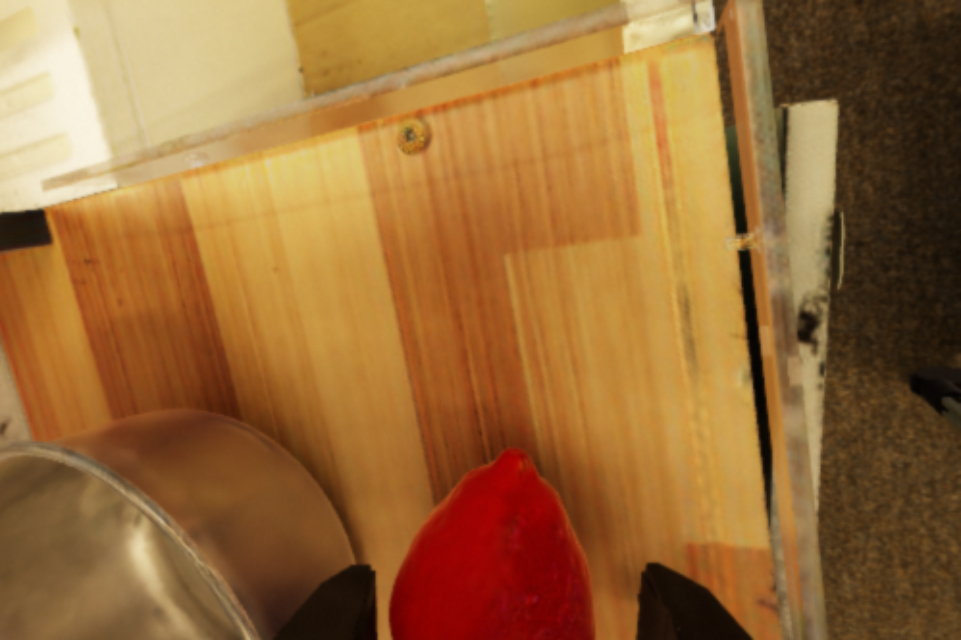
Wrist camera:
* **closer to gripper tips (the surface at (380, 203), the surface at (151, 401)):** The surface at (380, 203)
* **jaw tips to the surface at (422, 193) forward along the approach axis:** 3 centimeters
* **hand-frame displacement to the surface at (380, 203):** Left 3 centimeters, up 8 centimeters, forward 3 centimeters
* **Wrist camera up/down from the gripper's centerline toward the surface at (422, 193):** Up
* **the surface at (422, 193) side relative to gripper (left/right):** Left
